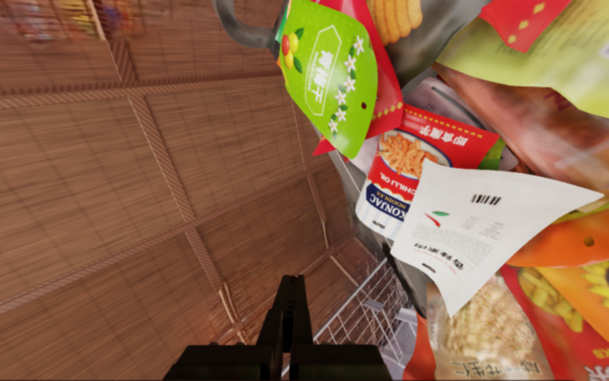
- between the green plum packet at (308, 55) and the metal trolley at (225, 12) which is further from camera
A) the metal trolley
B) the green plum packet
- A
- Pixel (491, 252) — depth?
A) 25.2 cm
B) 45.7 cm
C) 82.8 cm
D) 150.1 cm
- A
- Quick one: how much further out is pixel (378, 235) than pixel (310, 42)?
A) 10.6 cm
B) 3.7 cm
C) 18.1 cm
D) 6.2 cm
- C
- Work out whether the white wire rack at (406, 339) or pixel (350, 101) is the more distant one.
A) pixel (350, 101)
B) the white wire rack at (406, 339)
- B
